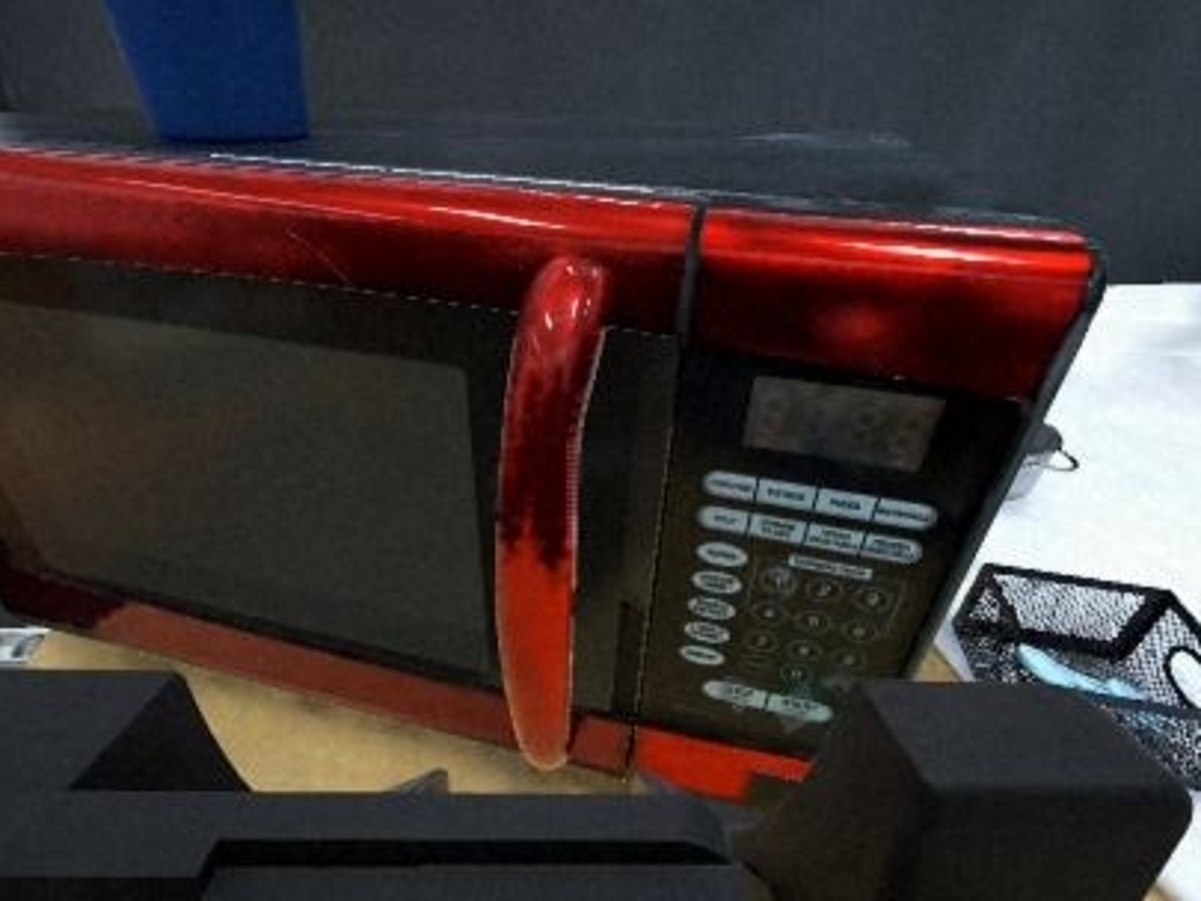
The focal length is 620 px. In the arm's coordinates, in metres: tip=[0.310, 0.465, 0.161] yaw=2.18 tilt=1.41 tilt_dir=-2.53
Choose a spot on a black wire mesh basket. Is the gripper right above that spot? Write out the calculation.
Black wire mesh basket: at (986, 576)
Where the gripper would land: below the image
Gap right in the image ≈ 0.275 m
Gap up in the image ≈ 0.203 m
Image right, in the arm's axes = (cos(yaw), sin(yaw)) = (cos(2.18), sin(2.18)) = (-0.572, 0.820)
Image up, in the arm's axes = (-sin(yaw), cos(yaw)) = (-0.820, -0.572)
Move = gap right × image right + gap up × image up = 0.275 × (-0.572, 0.820) + 0.203 × (-0.820, -0.572) = (-0.324, 0.109) m
New position = tip + move = (0.310, 0.465) + (-0.324, 0.109) = (-0.014, 0.574) m
Distance to move = √((-0.324)² + 0.109²) = 0.342 m
Lined up (within 0.02 m)? 0.342 ≥ 0.02, so no
